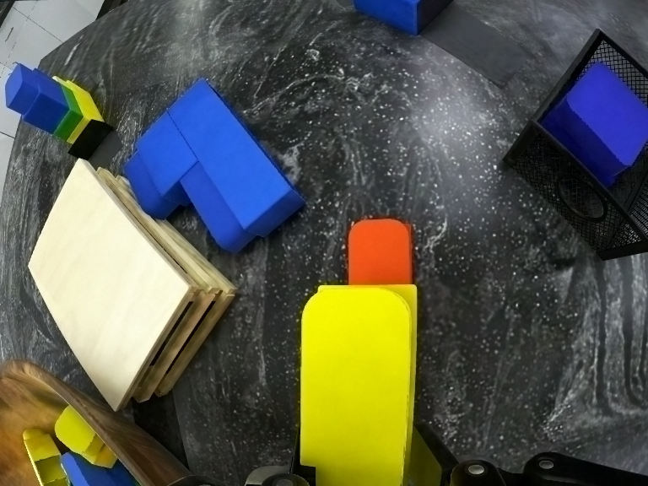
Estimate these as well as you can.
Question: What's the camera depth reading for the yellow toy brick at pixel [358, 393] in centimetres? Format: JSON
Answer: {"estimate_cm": 7.8}

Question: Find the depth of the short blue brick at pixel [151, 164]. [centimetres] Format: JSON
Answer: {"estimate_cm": 22.5}

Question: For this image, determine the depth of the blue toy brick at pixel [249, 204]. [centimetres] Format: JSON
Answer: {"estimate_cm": 20.0}

